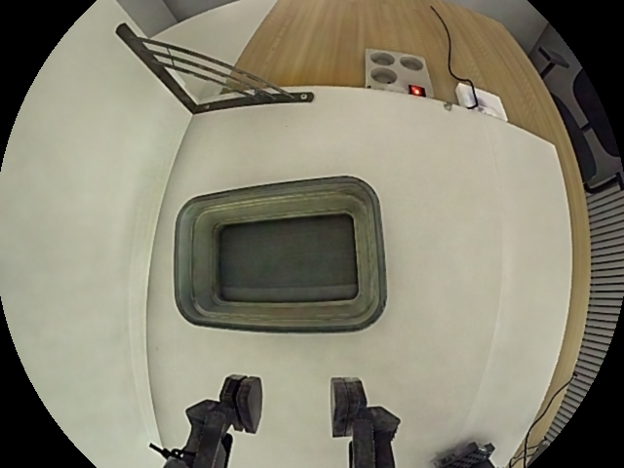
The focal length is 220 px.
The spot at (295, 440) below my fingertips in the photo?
Yes

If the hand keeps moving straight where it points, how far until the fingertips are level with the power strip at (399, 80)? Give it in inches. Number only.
5.0

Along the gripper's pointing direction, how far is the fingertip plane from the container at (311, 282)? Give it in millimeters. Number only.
86

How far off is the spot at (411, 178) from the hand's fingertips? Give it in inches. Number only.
8.4

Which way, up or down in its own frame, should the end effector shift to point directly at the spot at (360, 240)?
up

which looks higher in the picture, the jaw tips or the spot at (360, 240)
The spot at (360, 240)

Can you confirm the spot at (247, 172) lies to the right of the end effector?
No

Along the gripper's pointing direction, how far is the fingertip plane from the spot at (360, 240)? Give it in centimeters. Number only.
6.9

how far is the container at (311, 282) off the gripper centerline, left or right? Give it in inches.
0.4 to the right

